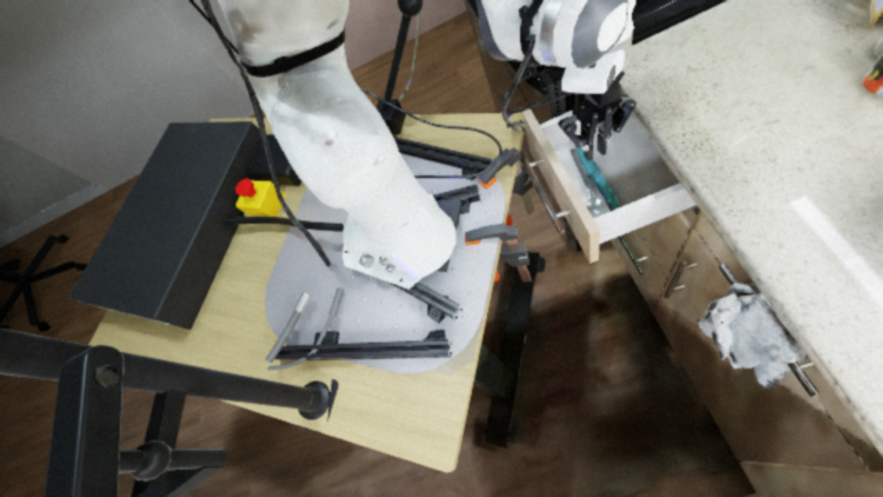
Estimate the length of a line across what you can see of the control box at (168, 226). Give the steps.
Actual size ~ 47.7 cm
Edges: (129, 314), (217, 121)
Size in pixels = sqrt((217 - 129)**2 + (314 - 121)**2) = 212 px
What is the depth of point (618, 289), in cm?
143.8
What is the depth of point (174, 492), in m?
0.387
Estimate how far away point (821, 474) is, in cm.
68.8
